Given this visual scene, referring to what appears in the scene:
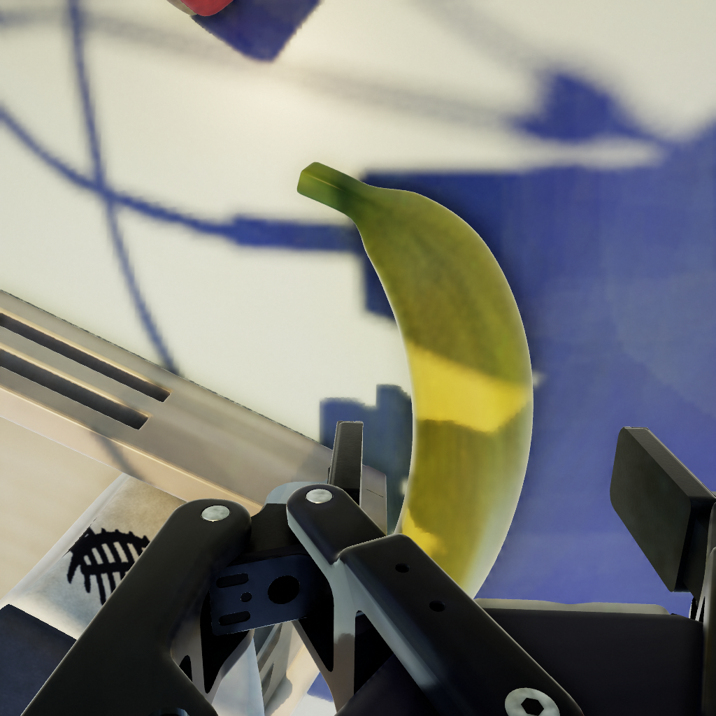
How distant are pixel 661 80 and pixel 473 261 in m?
0.080

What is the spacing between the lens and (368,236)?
175mm

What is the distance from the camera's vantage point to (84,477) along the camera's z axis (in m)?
0.224

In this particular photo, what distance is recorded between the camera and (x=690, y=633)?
0.088 meters

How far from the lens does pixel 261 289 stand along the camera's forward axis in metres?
0.207

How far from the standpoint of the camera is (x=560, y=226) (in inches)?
7.75

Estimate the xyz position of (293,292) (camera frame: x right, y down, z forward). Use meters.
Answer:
(-0.021, -0.022, 0.206)

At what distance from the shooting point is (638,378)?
211mm

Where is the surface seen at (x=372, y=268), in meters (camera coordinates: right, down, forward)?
(0.005, -0.029, 0.203)

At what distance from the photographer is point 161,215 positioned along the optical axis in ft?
0.657

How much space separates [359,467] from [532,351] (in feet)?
0.322

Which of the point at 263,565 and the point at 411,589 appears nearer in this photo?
the point at 411,589

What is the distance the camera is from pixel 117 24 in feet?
0.602

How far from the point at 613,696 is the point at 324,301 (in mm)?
149

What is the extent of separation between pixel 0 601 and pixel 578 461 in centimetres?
18.1

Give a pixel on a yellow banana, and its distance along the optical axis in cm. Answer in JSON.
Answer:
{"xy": [461, 531], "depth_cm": 19.0}

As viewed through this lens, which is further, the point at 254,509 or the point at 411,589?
the point at 254,509

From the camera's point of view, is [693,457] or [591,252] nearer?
[591,252]
